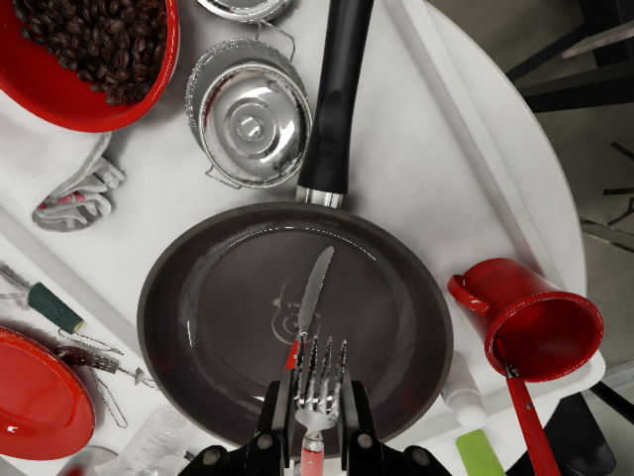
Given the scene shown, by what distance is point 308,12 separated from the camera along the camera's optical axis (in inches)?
8.82

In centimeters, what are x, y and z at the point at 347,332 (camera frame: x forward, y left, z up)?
(32.5, -3.6, -11.1)

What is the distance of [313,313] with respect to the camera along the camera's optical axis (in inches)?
12.31

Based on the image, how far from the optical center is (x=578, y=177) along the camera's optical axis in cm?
94.3

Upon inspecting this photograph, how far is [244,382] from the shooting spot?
36.1 cm

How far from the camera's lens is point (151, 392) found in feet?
1.293

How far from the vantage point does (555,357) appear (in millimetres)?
249

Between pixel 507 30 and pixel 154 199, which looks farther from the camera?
pixel 507 30

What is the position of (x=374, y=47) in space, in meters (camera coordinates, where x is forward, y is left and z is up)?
(0.229, -0.048, 0.158)

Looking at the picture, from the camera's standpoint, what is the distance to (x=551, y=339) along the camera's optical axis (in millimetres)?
261

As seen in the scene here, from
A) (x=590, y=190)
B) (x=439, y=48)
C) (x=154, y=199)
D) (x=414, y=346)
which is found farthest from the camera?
(x=590, y=190)

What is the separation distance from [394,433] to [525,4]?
3.703 feet

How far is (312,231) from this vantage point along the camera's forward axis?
0.285m

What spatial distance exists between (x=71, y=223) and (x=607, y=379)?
1850mm

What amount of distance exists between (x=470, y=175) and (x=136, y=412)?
0.541m

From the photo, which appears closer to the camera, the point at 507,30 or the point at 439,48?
the point at 439,48

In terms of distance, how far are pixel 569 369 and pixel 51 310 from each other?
0.546m
